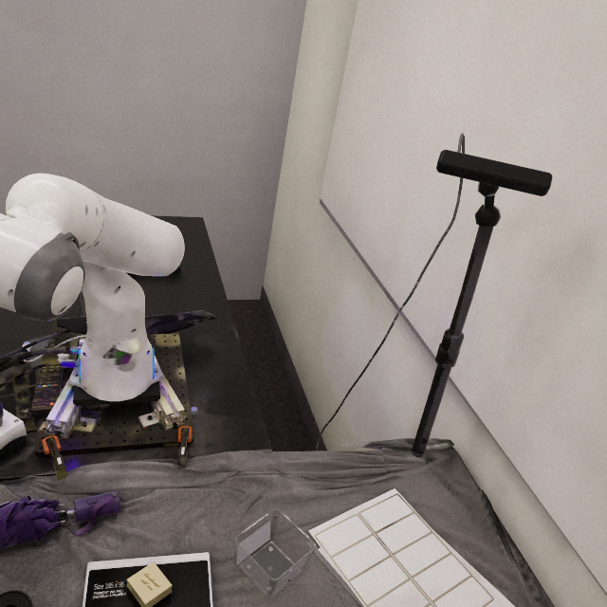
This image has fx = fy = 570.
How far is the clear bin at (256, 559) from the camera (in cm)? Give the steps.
Real size ≈ 11.5 cm
Edge pixels: (245, 575), (298, 527)
Size in pixels = sqrt((298 - 245)^2 + (575 - 527)^2) = 72 px
Depth = focal length * real size / size in pixels = 570 * 11.5 / 72 = 91.0 cm
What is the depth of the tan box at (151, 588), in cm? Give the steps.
Real size ≈ 5.6 cm
Edge pixels: (138, 570), (160, 600)
Size in pixels = sqrt((160 - 138)^2 + (600 - 570)^2) = 37 px
Depth = focal length * real size / size in pixels = 570 * 5.6 / 37 = 86.3 cm
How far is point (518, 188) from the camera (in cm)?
88.8
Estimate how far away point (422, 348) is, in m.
1.44
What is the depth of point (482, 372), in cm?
119.6
